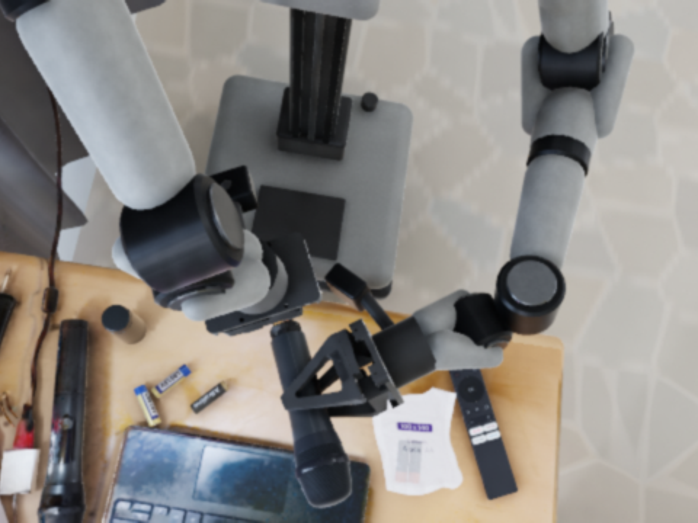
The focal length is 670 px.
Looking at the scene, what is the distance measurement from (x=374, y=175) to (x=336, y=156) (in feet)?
0.33

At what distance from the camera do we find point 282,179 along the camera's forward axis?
5.112 feet

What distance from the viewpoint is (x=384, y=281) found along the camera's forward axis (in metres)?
1.53

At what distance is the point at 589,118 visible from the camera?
699mm

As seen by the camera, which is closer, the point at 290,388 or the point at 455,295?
the point at 290,388

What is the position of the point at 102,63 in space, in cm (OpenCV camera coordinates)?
(-13.5, -10.9, 37.2)

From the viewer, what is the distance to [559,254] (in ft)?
2.12

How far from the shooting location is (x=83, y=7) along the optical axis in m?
0.36

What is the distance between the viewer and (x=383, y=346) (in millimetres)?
622

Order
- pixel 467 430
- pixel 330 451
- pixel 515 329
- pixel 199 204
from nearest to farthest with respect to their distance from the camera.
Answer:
pixel 199 204 < pixel 330 451 < pixel 515 329 < pixel 467 430

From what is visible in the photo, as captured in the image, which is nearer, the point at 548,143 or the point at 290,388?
the point at 290,388

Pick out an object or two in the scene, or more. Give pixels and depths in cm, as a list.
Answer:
- black remote control [489,433]: 84.2 cm
- white plastic bag [406,453]: 82.2 cm
- black microphone [327,488]: 58.8 cm

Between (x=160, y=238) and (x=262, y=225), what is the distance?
3.666 ft

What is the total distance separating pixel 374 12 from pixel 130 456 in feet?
2.05

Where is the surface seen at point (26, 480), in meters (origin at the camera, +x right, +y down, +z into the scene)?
(-0.370, 0.251, 0.778)

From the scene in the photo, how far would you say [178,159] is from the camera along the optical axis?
40.4 cm

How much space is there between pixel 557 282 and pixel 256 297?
286 mm

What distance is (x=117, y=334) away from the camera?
77.9cm
